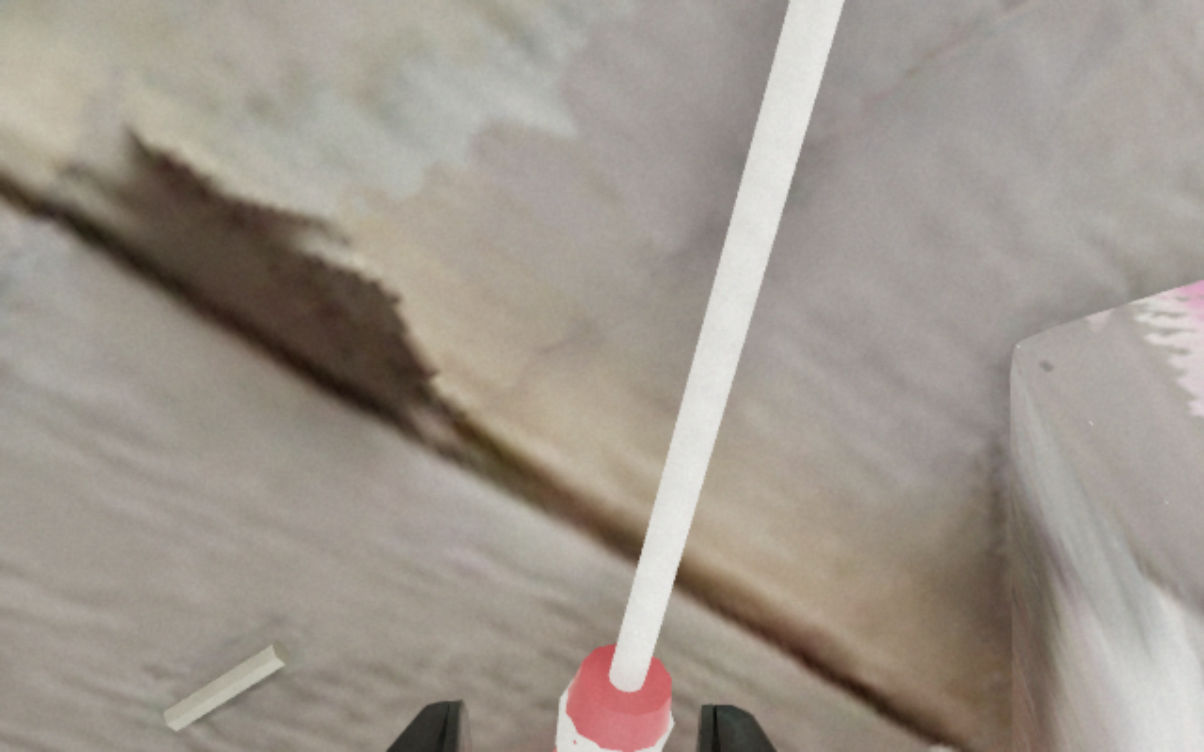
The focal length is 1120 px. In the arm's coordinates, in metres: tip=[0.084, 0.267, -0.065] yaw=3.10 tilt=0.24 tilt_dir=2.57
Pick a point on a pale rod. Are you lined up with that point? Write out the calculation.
Pale rod: at (243, 670)
Going straight down, the gripper lands at: (529, 554)
Gap right in the image: about -0.030 m
Gap up in the image: about -0.008 m
Image right, in the arm's axes = (cos(yaw), sin(yaw)) = (cos(3.10), sin(3.10)) = (-0.999, 0.042)
Image up, in the arm's axes = (-sin(yaw), cos(yaw)) = (-0.042, -0.999)
Move = gap right * image right + gap up * image up = -0.030 * (-0.999, 0.042) + (-0.008) * (-0.042, -0.999) = (0.030, 0.007) m
Goal = tip + move = (0.084, 0.267) + (0.030, 0.007) = (0.114, 0.274) m
Length of the move = sqrt(0.030^2 + 0.007^2) = 0.031 m
Lined up (within 0.02 m)? 0.031 >= 0.02, so no
